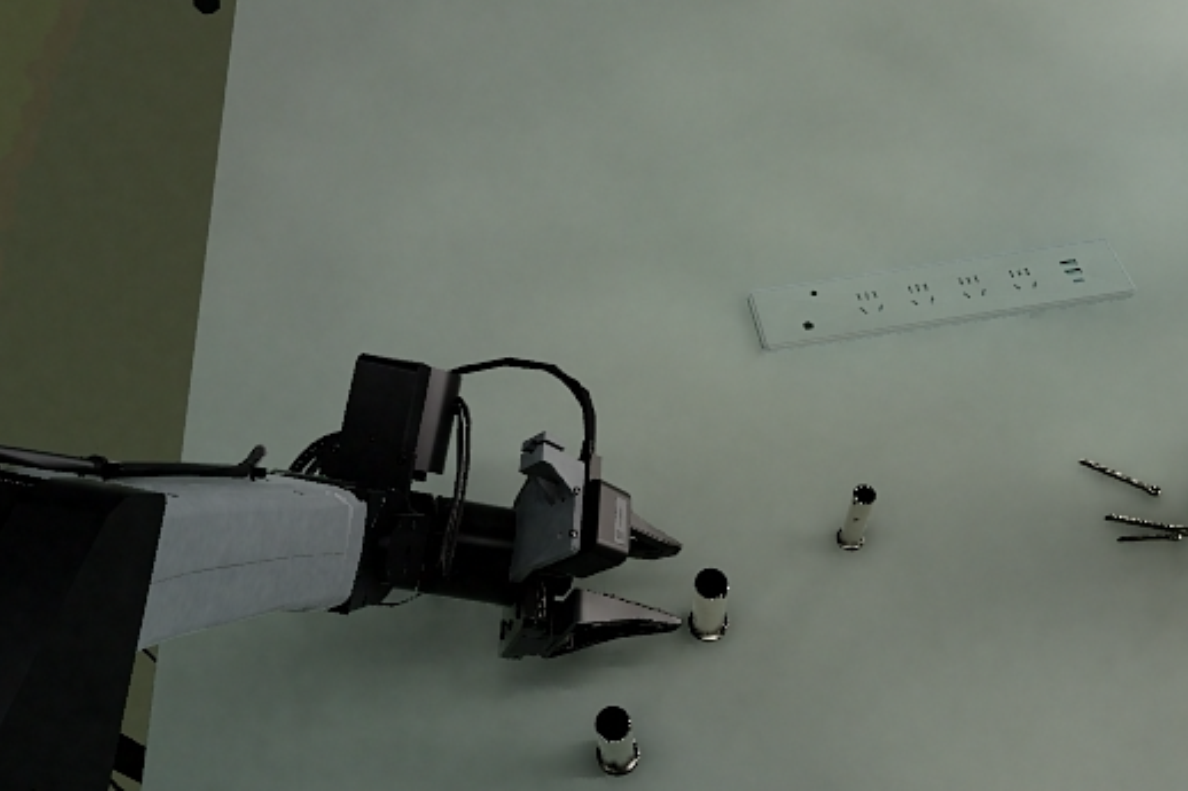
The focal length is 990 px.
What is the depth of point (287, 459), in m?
0.735
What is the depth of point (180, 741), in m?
0.620
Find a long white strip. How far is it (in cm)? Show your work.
Position in the image: (902, 299)
Edges: (754, 322), (1123, 266)
Span in the image = √((1123 − 754)² + (322 − 266)²) = 373 px
Physical span ≈ 29.6 cm
Distance from the camera = focal length × physical span ÷ span in the image = 990 × 29.6 ÷ 373 = 78.6 cm
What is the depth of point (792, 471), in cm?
70.4
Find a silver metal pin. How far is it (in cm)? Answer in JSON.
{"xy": [712, 601], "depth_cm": 58.8}
